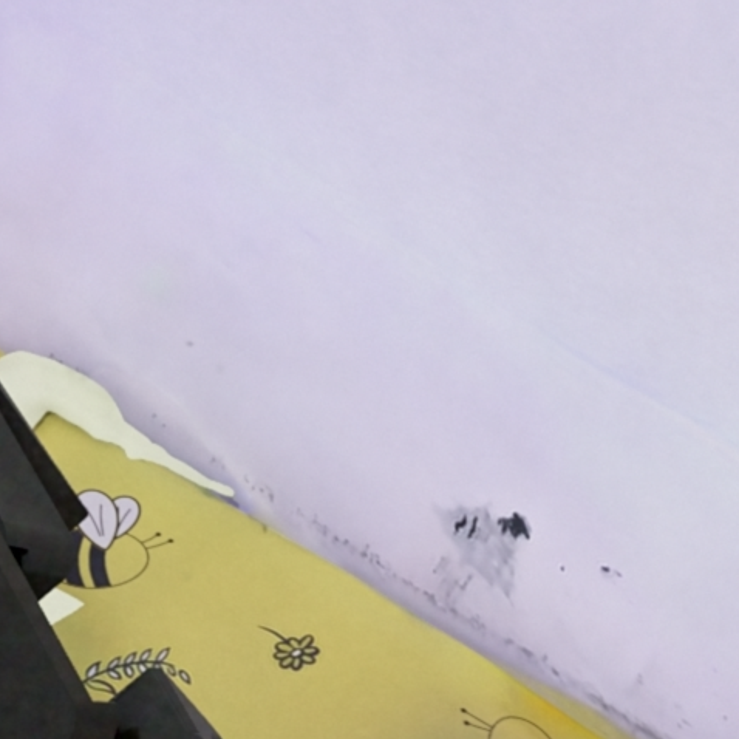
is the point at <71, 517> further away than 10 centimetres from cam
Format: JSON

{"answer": true}

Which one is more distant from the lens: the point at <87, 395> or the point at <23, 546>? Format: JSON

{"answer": "point at <87, 395>"}

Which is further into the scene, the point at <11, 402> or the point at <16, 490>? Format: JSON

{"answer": "point at <11, 402>"}

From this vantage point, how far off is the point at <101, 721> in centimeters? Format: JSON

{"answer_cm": 21.3}

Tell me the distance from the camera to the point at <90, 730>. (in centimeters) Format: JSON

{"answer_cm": 21.0}

